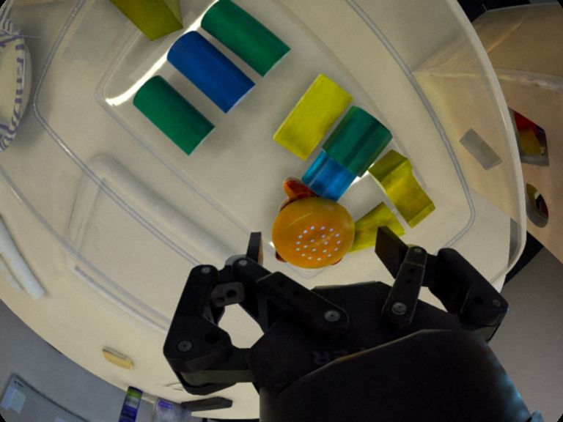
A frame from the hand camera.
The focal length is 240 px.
Which way to the flat yellow block at 296,133 from the tool tip, left or right?
Answer:
Left, as far as I can tell.
Measure the sideways offset of the orange toy at 303,245 from the jaws. In cm, please. A rough figure will do.
Answer:
1 cm to the left, more or less.
What is the fingertip distance to the yellow arch at 405,203? In cm, please. A rough figure will do.
Answer:
Roughly 8 cm.
Looking down from my wrist, is the point at 411,174 off to my left?
Answer:
No
What left-right and up-down translation of the end effector aligns it with the point at 310,142, leaving depth alone? In cm, please. A rough figure will do.
Answer:
The offset is 1 cm to the left and 7 cm up.
Figure out the distance from the fingertips to the point at 321,159. In cm, please. A rough figure will do.
Answer:
The gap is 6 cm.
